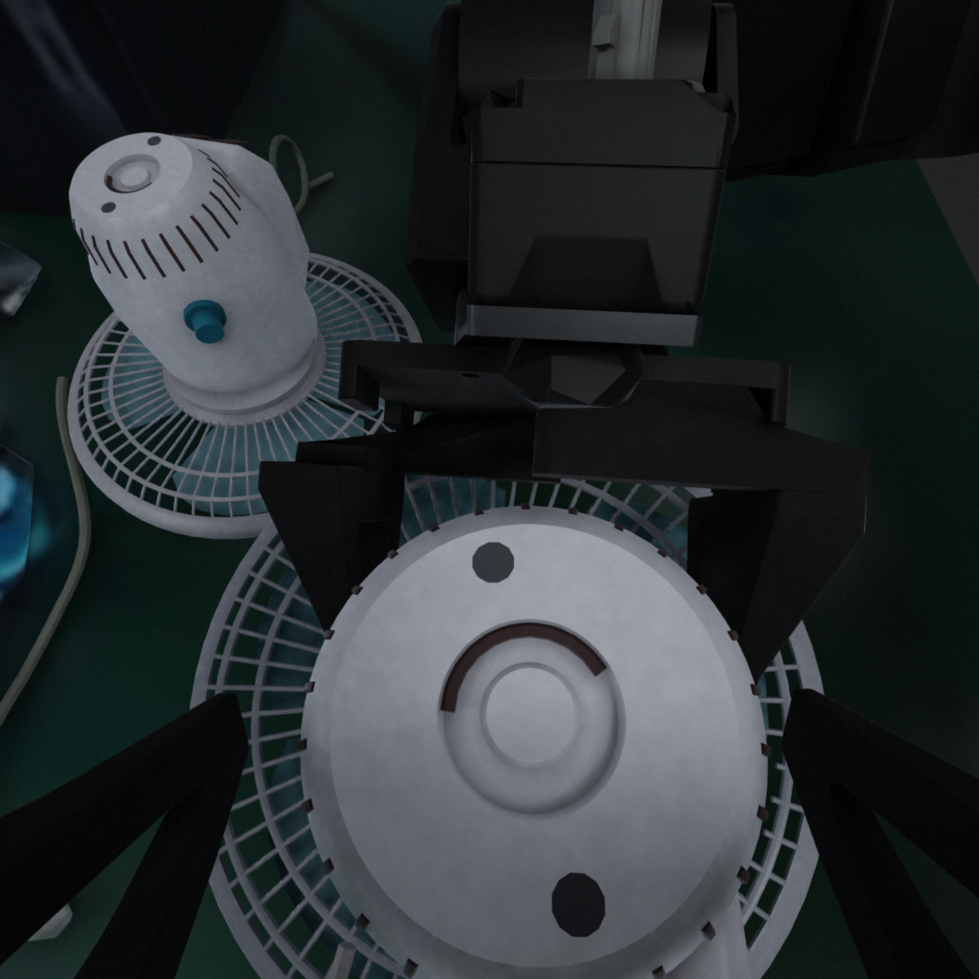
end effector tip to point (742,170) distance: 10 inches.
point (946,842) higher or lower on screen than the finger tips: Lower.
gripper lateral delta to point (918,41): Right by 7 inches.
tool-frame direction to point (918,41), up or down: Up.
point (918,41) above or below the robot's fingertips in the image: Above.
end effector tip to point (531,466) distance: 3 inches.
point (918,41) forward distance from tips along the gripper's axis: 9 inches.
